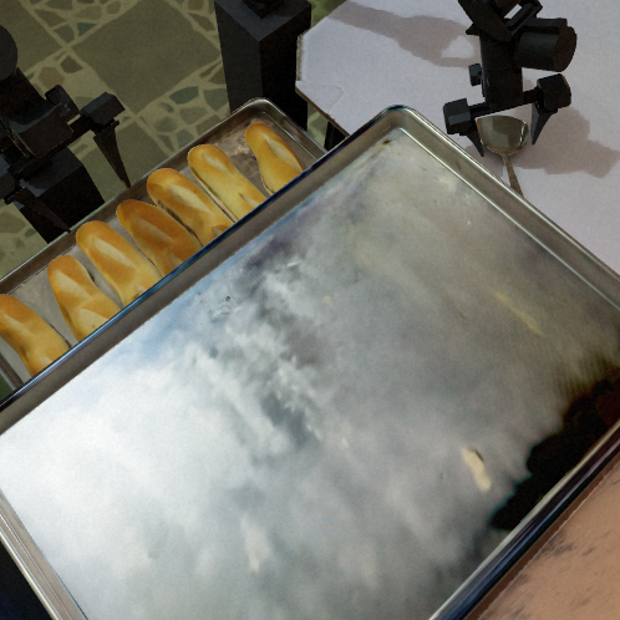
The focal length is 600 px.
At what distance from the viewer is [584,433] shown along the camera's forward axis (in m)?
0.625

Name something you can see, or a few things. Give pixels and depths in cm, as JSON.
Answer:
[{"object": "metal spatula", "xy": [499, 133], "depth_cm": 112.6}, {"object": "golden baguette", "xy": [224, 191], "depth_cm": 101.5}]

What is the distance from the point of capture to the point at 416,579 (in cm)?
57.1

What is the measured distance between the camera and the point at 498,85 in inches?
36.35

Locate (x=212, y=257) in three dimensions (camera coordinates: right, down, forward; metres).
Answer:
(-0.114, -0.061, 0.695)

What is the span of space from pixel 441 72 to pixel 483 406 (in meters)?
0.775

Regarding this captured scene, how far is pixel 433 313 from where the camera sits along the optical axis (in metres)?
0.682

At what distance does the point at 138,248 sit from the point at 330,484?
1.974ft

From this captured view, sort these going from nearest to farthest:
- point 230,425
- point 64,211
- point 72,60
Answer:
point 230,425, point 64,211, point 72,60

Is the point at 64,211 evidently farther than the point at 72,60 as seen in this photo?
No

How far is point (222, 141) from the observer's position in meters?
1.119

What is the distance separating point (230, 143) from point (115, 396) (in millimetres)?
625

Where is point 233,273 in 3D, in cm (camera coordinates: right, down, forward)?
(-9.0, -4.3, 70.1)

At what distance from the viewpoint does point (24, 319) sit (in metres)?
0.921

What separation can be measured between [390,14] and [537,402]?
90.4 centimetres

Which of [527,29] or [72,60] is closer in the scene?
[527,29]

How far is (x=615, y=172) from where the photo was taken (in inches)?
43.53

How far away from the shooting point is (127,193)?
3.447 ft
